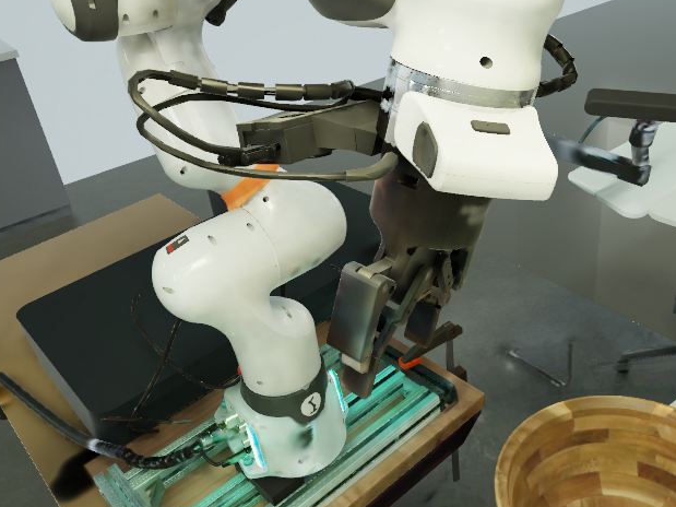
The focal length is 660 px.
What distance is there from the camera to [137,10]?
2.212 ft

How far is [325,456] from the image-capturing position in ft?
3.05

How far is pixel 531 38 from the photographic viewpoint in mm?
347

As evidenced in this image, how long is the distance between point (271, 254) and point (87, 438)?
0.54 metres

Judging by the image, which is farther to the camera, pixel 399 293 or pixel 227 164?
pixel 399 293

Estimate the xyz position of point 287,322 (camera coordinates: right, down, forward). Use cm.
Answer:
(-6.3, 8.7, 82.9)

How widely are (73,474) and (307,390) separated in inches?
17.92

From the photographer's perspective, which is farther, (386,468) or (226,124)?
(386,468)

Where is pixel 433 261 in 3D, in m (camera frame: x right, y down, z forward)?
(0.064, 0.006, 0.444)

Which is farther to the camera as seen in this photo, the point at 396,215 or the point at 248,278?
the point at 248,278

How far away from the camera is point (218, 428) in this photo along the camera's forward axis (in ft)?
3.17

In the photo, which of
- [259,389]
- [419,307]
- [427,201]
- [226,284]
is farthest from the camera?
[259,389]

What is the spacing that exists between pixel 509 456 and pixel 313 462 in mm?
275

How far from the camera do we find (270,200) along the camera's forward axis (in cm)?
77.8

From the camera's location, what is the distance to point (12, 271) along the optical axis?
1649 millimetres

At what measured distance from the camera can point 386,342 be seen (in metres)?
0.43

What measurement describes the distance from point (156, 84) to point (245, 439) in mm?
503

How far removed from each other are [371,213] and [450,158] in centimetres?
10.8

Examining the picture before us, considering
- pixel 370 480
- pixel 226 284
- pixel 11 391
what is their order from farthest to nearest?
1. pixel 11 391
2. pixel 370 480
3. pixel 226 284

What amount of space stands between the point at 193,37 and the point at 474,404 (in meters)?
0.70

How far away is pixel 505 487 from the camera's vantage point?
0.76 meters

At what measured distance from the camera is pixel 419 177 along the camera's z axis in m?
0.38

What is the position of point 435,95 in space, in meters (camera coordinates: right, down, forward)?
(0.052, -0.085, 0.355)
